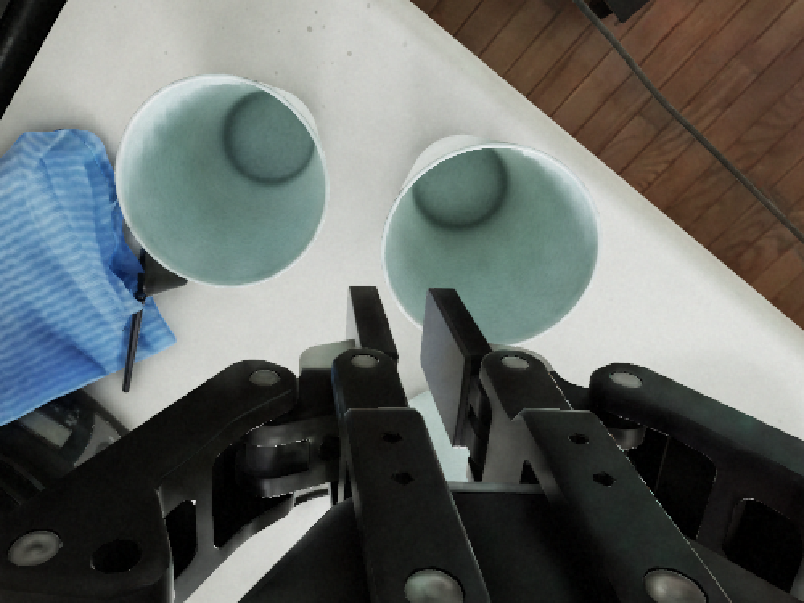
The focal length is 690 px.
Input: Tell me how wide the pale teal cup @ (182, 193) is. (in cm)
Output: 9.0cm
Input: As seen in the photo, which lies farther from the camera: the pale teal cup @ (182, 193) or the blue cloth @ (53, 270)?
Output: The blue cloth
